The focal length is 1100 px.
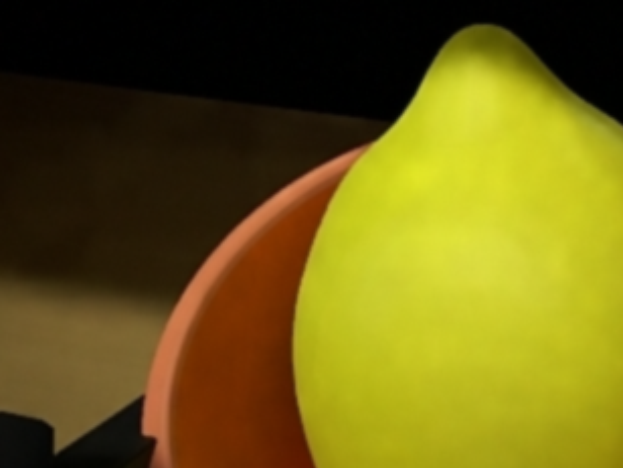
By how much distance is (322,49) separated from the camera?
0.228m

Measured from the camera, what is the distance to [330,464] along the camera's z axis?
9.2cm

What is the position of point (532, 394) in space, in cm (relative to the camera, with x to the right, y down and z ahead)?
(1.6, 1.2, 8.0)

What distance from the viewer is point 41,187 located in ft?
0.781

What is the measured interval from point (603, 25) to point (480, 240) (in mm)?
128

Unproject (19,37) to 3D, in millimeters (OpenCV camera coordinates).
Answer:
(-62, -44, 260)

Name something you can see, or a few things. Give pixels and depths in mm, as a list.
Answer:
- yellow lemon (500, 458): 82 mm

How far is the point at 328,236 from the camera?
0.092 m

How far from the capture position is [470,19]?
0.681 feet

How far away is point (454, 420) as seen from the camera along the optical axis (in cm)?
8.2

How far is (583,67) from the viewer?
205mm

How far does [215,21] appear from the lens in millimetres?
234
